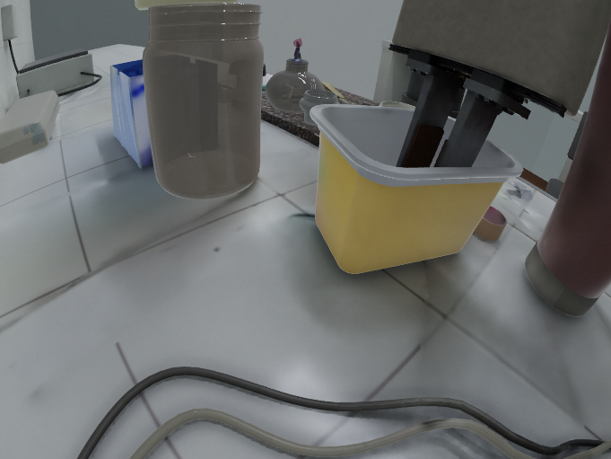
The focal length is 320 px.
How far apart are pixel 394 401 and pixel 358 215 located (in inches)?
3.65

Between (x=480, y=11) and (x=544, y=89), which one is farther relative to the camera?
(x=480, y=11)

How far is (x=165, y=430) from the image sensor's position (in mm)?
104

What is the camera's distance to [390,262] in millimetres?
196

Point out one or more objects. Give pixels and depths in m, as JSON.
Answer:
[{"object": "beige cable", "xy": [446, 424], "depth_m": 0.106}, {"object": "black cable", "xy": [370, 404], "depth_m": 0.121}, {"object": "large jar", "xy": [204, 66], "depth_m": 0.175}, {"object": "round translucent flask", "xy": [289, 88], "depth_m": 0.365}]

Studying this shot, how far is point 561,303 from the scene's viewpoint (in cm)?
17.5

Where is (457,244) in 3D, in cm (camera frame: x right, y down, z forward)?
(10.8, 1.0, 20.9)

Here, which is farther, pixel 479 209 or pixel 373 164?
pixel 479 209

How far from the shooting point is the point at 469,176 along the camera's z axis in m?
0.15

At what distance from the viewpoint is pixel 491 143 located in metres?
0.19

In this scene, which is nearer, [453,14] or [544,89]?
[544,89]

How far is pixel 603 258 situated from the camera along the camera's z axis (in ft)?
0.47

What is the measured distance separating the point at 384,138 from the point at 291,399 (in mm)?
183

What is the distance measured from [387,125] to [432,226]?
8.4cm

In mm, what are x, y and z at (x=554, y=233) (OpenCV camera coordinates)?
(178, 2, 178)

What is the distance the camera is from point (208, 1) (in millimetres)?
172

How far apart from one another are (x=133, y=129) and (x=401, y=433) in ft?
0.99

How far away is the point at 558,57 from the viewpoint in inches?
3.76
